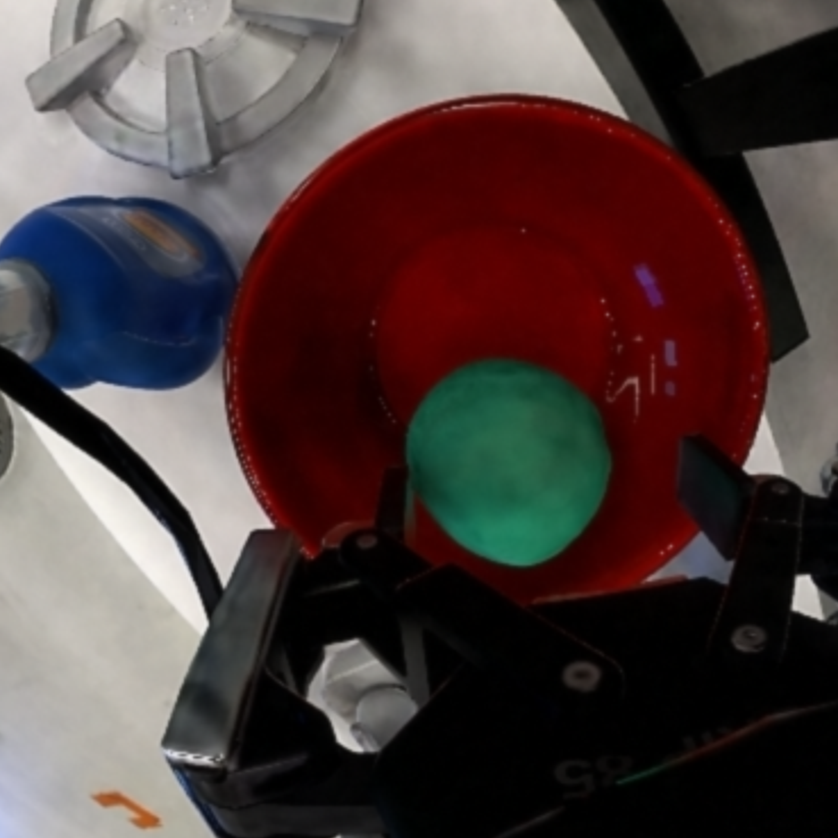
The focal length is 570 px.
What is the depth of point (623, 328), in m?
0.20
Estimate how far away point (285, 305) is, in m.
0.16
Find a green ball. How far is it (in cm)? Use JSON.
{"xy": [496, 430], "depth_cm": 14.8}
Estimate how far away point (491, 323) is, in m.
0.20
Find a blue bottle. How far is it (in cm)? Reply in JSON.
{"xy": [119, 262], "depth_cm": 13.2}
